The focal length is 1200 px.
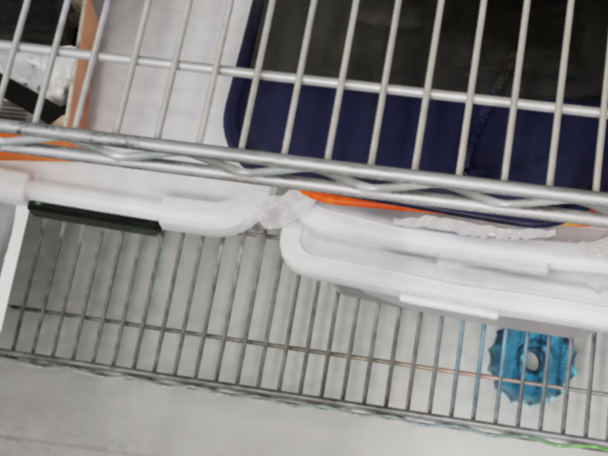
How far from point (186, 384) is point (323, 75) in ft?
1.160

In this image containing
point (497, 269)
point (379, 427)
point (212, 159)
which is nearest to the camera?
point (212, 159)

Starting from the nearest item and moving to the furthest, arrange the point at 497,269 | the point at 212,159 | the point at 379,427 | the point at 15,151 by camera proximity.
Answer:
the point at 212,159
the point at 15,151
the point at 497,269
the point at 379,427

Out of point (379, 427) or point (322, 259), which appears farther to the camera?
point (379, 427)

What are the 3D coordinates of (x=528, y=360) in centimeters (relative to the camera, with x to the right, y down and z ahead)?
(23.3, 13.8, 124.2)

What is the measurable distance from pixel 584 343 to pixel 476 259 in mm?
350

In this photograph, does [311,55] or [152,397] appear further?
[152,397]

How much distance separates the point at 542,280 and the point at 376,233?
0.451 ft

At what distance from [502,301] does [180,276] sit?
18.48 inches

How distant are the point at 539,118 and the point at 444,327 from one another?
1.244 feet

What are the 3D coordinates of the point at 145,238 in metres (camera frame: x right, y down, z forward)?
(-0.175, 0.012, 1.333)

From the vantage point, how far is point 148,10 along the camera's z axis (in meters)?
0.581

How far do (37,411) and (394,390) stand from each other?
37.9cm

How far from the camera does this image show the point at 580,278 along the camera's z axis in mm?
944

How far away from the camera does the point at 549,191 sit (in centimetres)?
52.2

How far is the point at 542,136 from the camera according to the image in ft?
3.057

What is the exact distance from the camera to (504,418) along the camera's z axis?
1.225 meters

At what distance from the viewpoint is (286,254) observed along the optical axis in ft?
3.198

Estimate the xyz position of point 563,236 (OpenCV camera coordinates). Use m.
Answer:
(0.204, 0.007, 0.941)

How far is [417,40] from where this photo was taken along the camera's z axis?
96.3cm

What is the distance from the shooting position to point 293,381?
4.141 ft

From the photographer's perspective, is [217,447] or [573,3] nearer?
[573,3]

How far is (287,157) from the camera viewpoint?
54.1 centimetres
